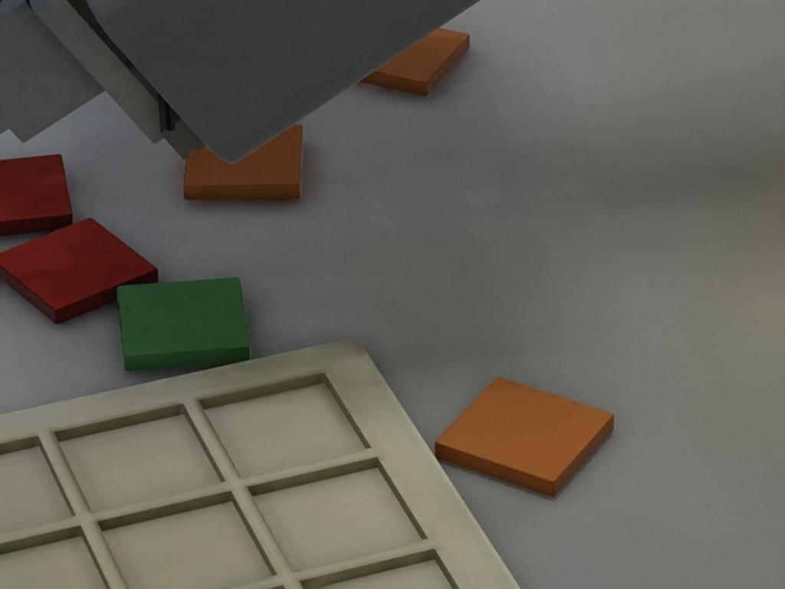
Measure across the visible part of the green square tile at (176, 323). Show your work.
Actual size ~ 2.5 cm
Opposite edges: (120, 328), (245, 319)
Apparent size = sqrt((245 - 120)**2 + (328 - 319)**2) = 125 px
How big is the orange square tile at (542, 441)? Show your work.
Actual size ~ 2.6 cm
Opposite edges: (460, 414), (589, 457)
Apparent size = sqrt((589 - 460)**2 + (457 - 414)**2) = 136 px
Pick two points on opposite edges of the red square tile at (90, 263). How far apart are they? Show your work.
Actual size ~ 2.5 cm
Opposite edges: (17, 293), (131, 247)
Apparent size = sqrt((131 - 17)**2 + (293 - 247)**2) = 123 px
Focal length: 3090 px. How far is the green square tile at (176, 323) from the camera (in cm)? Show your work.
Distance = focal length * actual size / apparent size = 3090 * 2.5 / 125 = 61.8 cm
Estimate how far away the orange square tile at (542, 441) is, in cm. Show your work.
Distance = focal length * actual size / apparent size = 3090 * 2.6 / 136 = 59.1 cm
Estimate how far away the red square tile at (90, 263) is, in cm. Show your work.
Distance = focal length * actual size / apparent size = 3090 * 2.5 / 123 = 62.8 cm
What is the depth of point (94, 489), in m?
0.564
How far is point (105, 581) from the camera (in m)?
0.540
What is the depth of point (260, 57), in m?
0.542
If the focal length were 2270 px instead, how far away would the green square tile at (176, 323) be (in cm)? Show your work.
Distance = focal length * actual size / apparent size = 2270 * 2.5 / 125 = 45.4 cm
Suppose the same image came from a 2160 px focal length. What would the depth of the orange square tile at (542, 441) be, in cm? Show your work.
Distance = focal length * actual size / apparent size = 2160 * 2.6 / 136 = 41.3 cm
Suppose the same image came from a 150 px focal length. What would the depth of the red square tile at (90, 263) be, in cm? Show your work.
Distance = focal length * actual size / apparent size = 150 * 2.5 / 123 = 3.0 cm
